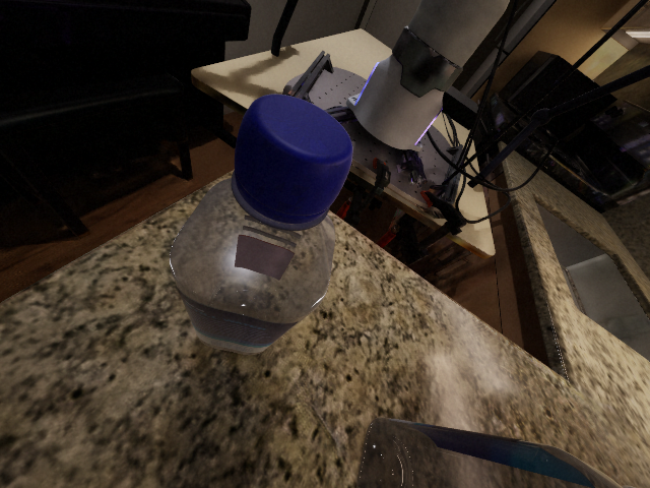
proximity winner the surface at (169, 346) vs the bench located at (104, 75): the surface at (169, 346)
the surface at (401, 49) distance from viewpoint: 34 cm
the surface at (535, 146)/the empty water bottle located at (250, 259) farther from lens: the surface at (535, 146)
